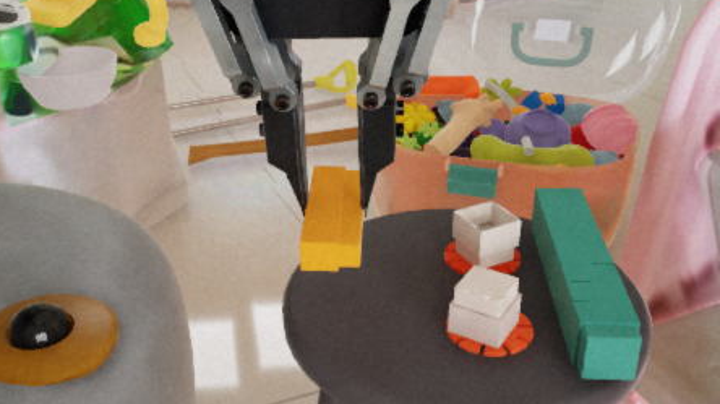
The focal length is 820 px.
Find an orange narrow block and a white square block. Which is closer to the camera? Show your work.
Orange narrow block: pixel (326, 197), depth: about 33.4 cm
White square block: pixel (484, 223), depth: about 36.9 cm
Compare the depths: 33.4 < 36.9
Answer: orange narrow block
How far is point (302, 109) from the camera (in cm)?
30.7
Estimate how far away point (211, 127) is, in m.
1.526
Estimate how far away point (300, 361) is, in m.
0.322
